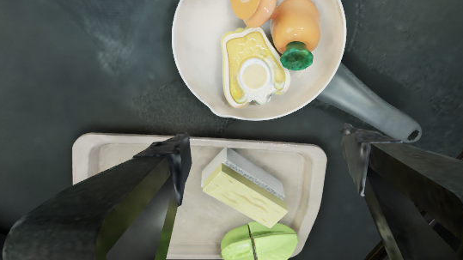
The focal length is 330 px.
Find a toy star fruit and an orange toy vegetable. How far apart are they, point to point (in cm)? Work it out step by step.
Toy star fruit: at (231, 243), depth ≈ 31.0 cm
Orange toy vegetable: at (298, 18), depth ≈ 21.8 cm
Gap in the image plane ≈ 19.5 cm
Depth gap = 31.0 - 21.8 = 9.2 cm
Total distance = √(gap in the image plane² + depth gap²) = √(19.5² + 9.2²) = 21.6 cm
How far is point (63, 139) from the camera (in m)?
0.275
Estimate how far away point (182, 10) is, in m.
0.216
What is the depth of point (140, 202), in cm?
9.1
